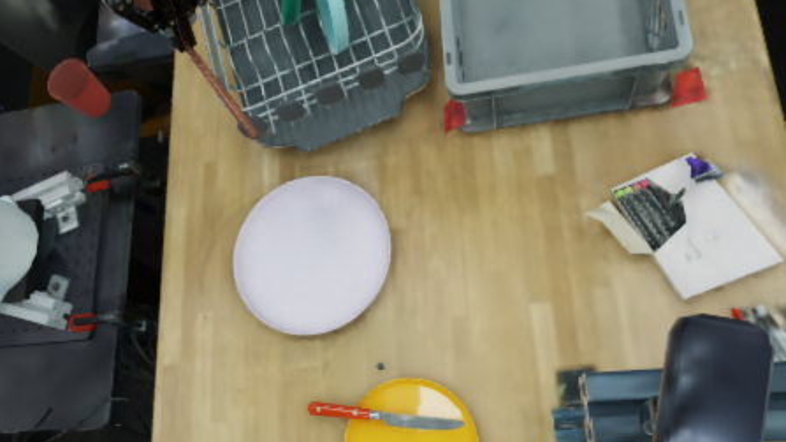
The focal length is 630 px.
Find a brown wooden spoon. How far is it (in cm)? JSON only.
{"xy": [252, 129], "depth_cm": 71.6}
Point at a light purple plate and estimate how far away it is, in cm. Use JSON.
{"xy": [305, 240], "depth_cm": 96.2}
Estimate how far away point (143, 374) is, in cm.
107.0
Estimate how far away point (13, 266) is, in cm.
98.7
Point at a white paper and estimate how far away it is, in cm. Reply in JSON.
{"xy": [674, 184], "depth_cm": 82.3}
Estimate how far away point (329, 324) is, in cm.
91.5
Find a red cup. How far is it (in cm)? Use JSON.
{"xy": [62, 80], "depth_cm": 110.6}
